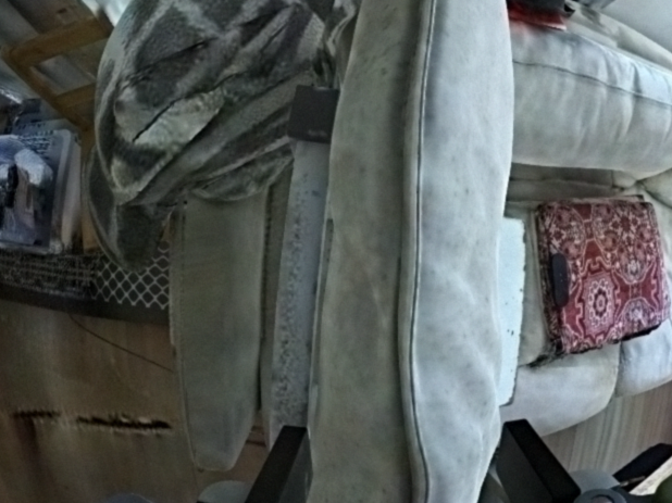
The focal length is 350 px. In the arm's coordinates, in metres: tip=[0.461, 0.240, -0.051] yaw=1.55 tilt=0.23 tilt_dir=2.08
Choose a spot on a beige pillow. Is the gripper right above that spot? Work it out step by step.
Beige pillow: pixel (403, 271)
Spot straight below the gripper: (399, 433)
Gap right in the picture ≈ 0.001 m
Gap up in the picture ≈ 0.055 m
Picture right, in the arm's axes = (cos(yaw), sin(yaw)) = (cos(1.55), sin(1.55)) = (0.021, 1.000)
Picture up, in the arm's axes = (-sin(yaw), cos(yaw)) = (-1.000, 0.021)
Move = gap right × picture right + gap up × picture up = 0.001 × (0.021, 1.000) + 0.055 × (-1.000, 0.021) = (-0.055, 0.002) m
Target = tip + move = (0.461, 0.240) + (-0.055, 0.002) = (0.406, 0.242) m
Length of the move = √((-0.055)² + 0.002²) = 0.055 m
Lined up (within 0.02 m)? 0.055 ≥ 0.02, so no
